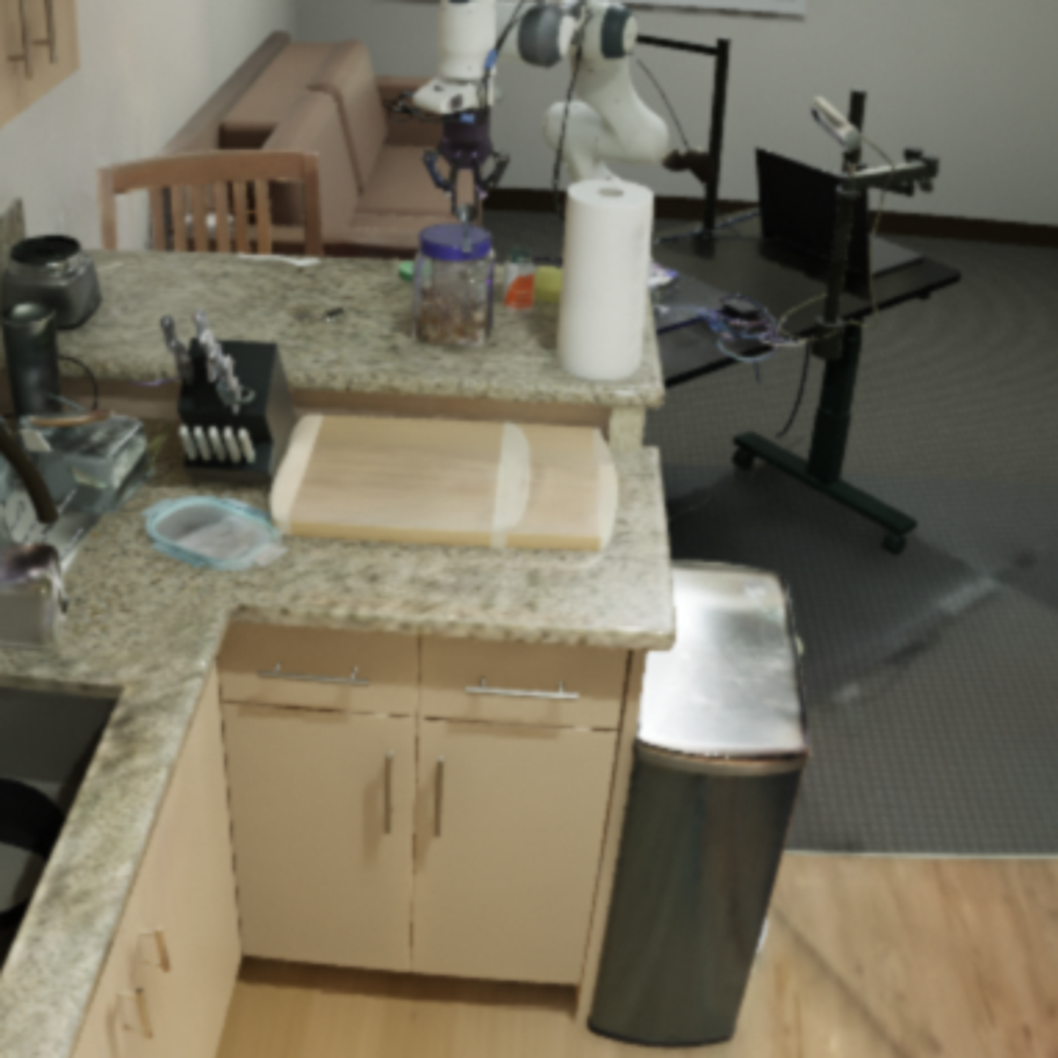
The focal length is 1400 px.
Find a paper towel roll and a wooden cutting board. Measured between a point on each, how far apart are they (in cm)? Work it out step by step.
Paper towel roll: at (627, 209), depth: about 198.1 cm
Wooden cutting board: at (569, 505), depth: about 194.7 cm
Gap across the image: about 43.7 cm
Depth gap = 198.1 - 194.7 = 3.4 cm
Straight-line distance = sqrt(gap across the image^2 + depth gap^2) = sqrt(43.7^2 + 3.4^2) = 43.8 cm
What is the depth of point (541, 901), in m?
2.03
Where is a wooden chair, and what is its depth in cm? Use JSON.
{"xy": [220, 162], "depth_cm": 294.5}
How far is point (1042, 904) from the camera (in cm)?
230.4
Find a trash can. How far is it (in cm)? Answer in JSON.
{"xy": [696, 970], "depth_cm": 200.7}
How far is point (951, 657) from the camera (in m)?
3.00
